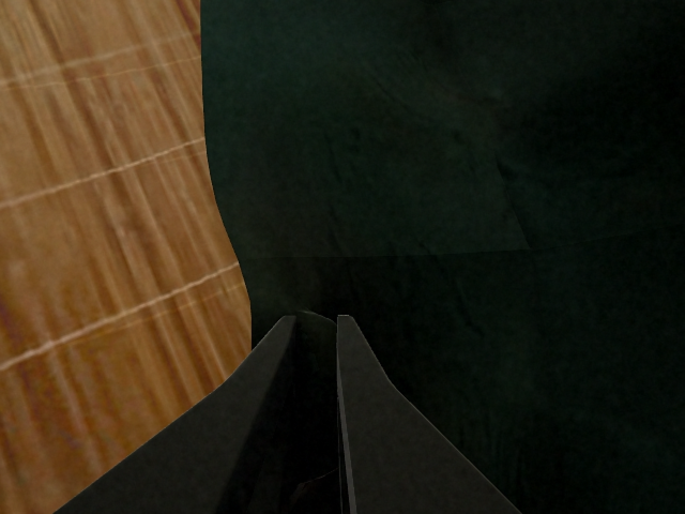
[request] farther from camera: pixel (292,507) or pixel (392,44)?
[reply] pixel (392,44)
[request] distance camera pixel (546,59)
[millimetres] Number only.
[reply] 243
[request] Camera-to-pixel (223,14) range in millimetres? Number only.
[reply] 152
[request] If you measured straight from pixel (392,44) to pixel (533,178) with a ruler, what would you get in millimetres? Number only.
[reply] 87
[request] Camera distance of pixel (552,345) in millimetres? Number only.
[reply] 212
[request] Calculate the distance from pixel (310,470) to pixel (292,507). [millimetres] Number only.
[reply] 15
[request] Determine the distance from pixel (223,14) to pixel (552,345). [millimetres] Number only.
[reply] 177
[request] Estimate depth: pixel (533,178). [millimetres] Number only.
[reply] 228
